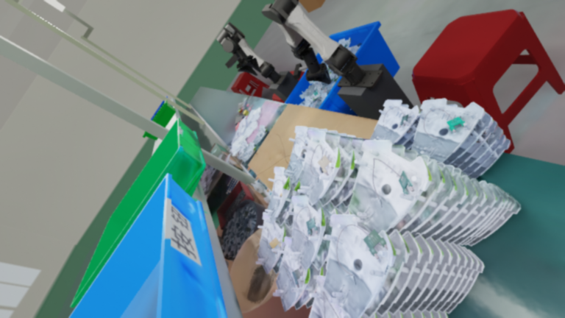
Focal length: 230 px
**Question:** What's the distance to the plastic shell at (372,213) from the camera position in cm? No need to be exact. Digits only.
**Answer:** 30

**Question:** Please compute the straight-line distance between the plastic shell at (372,213) and pixel (474,121). Give it in cm. No need to be exact. Digits only.
**Answer:** 24

**Question:** how far away is pixel (263,65) from the camera in this shot
Give it in cm. No need to be exact. Digits only.
**Answer:** 148

**Question:** What depth does the camera see pixel (454,288) at in cm? No need to be exact. Digits only.
**Answer:** 35

